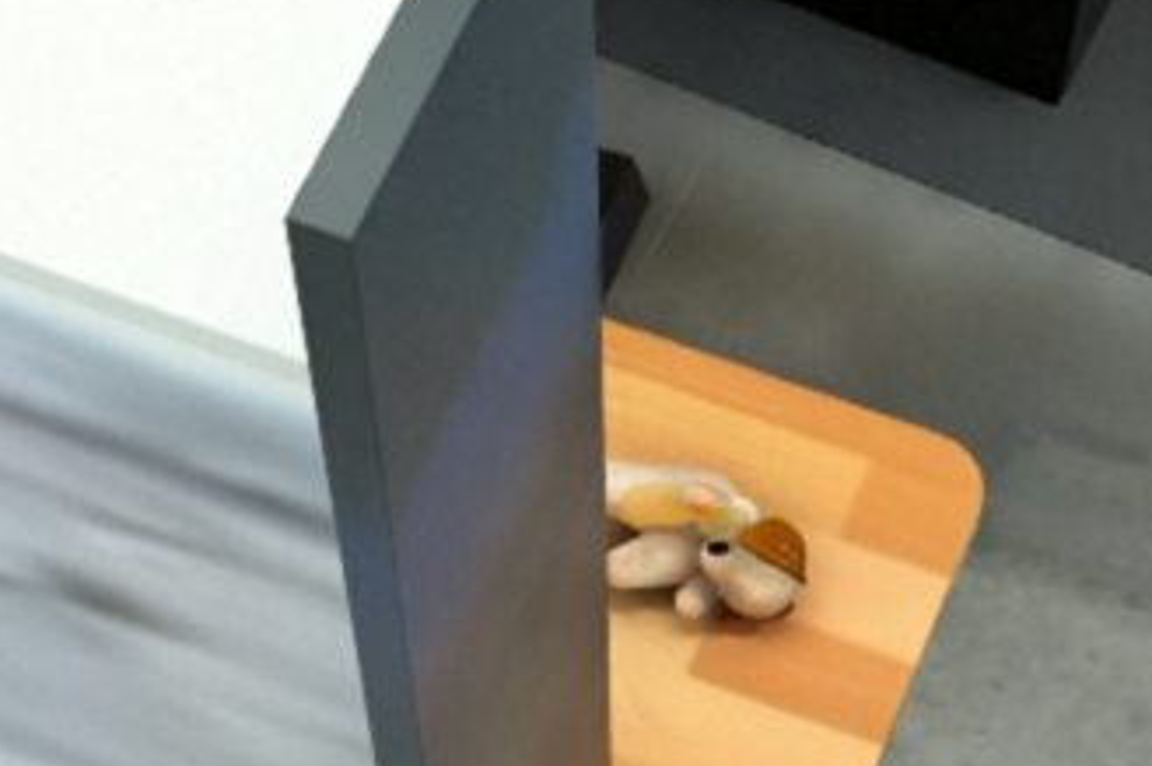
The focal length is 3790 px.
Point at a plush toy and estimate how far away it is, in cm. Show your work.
Pixel: (758, 571)
Endpoints: (632, 538), (804, 550)
Size in pixels = sqrt((804 - 632)**2 + (550 - 538)**2) = 172 px
Physical size ~ 5.1 cm
Distance = focal length * physical size / size in pixels = 3790 * 5.1 / 172 = 112.4 cm
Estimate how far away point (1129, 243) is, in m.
1.87
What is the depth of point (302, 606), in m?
0.82
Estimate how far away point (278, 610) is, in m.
0.83
